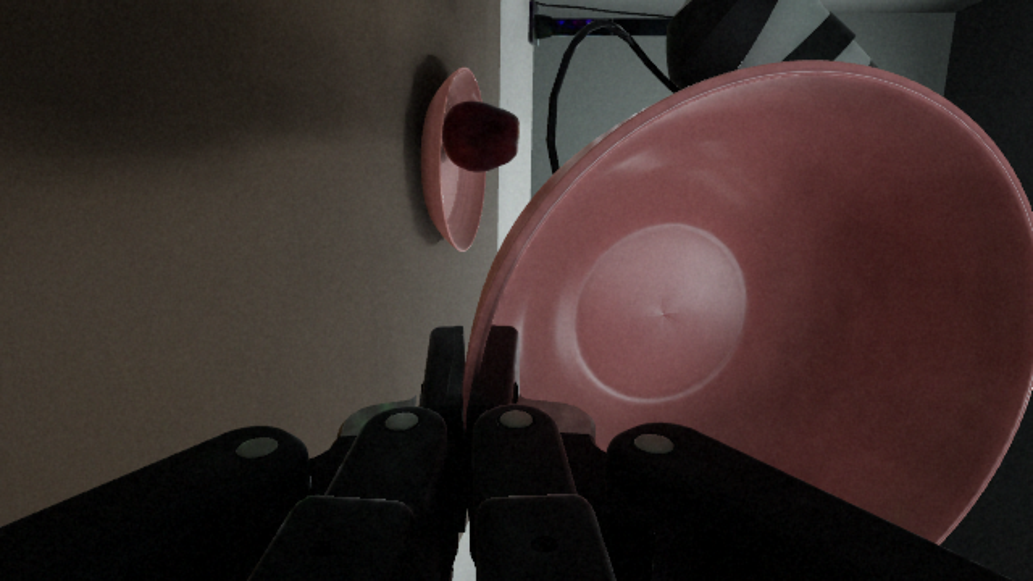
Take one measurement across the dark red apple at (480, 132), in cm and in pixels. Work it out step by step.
Real size ≈ 7.4 cm
Edge pixels: (480, 102), (480, 172)
Size in the image = 172 − 102 = 70 px
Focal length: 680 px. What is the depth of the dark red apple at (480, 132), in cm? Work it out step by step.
Distance from the camera = focal length × real size / size in the image = 680 × 7.4 / 70 = 71.9 cm
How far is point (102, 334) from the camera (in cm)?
29.6
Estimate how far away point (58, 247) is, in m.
0.27
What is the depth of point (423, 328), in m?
0.73
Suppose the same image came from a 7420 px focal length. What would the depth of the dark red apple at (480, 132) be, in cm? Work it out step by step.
Distance from the camera = focal length × real size / size in the image = 7420 × 7.4 / 70 = 784.4 cm
